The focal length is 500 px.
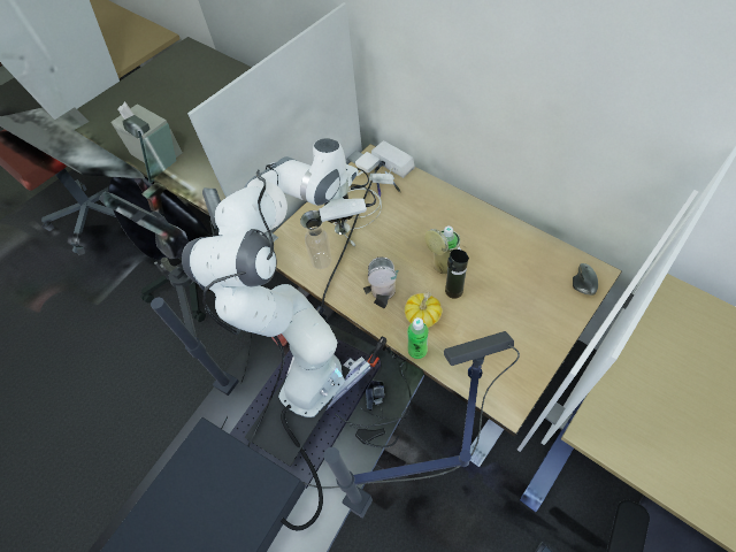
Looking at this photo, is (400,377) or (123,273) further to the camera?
(123,273)

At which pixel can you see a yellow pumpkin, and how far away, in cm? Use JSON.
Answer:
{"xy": [428, 313], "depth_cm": 171.4}

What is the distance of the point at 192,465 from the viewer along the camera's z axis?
1.462 meters

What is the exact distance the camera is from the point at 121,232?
120.21 inches

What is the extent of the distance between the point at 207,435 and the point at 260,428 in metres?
0.156

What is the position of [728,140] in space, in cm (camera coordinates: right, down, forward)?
(97.4, -36.5, 135.8)

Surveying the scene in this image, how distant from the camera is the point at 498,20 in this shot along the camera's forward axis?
5.067 ft

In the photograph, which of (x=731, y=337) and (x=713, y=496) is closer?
(x=713, y=496)

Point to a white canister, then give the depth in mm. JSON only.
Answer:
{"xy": [386, 281], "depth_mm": 1651}

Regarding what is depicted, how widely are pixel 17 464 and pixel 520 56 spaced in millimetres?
2725

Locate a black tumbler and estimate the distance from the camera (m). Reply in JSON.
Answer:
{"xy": [454, 293], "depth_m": 1.781}

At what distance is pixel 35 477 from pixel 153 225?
1389mm

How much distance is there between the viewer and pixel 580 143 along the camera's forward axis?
1665 mm

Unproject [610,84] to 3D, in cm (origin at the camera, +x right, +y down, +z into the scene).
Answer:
(70.3, -55.6, 146.0)

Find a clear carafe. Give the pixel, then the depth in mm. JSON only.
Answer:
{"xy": [320, 253], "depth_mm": 1828}

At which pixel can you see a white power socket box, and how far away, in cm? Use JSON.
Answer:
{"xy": [401, 169], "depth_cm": 211.5}

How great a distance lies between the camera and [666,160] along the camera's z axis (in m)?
1.512

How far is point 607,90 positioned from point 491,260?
68.3cm

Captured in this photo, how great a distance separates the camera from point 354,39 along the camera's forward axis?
6.578 ft

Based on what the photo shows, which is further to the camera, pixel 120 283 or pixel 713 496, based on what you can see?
pixel 120 283

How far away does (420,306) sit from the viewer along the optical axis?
1.728m

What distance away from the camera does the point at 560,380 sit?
2357mm
